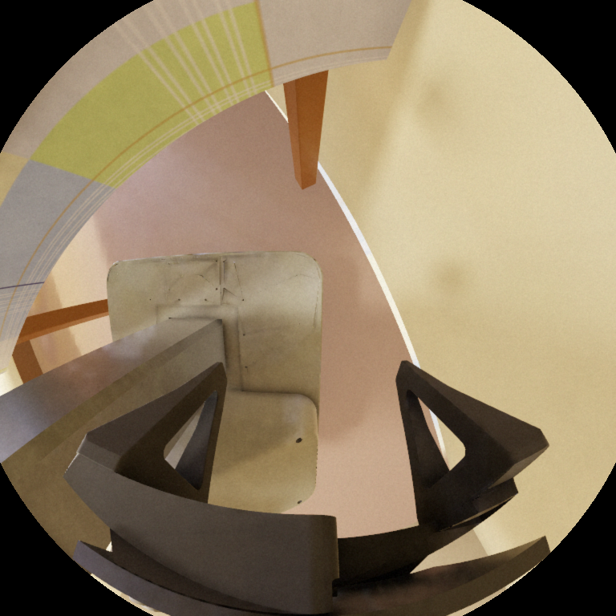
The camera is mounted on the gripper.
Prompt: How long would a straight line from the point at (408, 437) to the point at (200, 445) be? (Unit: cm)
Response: 9.5 centimeters

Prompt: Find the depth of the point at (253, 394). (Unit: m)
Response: 0.442 meters

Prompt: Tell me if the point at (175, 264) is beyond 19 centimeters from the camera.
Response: Yes

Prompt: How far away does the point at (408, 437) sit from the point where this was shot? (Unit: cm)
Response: 9.2 centimeters

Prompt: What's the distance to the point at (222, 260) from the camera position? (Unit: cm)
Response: 41.0 centimeters

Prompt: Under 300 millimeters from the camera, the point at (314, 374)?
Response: No

